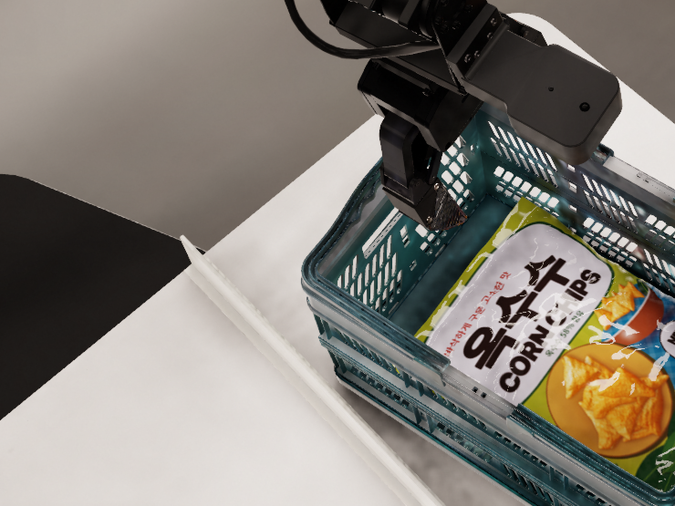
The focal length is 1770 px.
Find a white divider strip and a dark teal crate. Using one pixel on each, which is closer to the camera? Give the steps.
White divider strip: pixel (238, 311), depth ≈ 136.4 cm
Dark teal crate: pixel (514, 448), depth ≈ 119.6 cm
Compare the depths: 119.6 < 136.4
Closer: dark teal crate
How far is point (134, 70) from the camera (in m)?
2.437
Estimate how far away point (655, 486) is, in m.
1.204
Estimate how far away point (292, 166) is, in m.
2.320
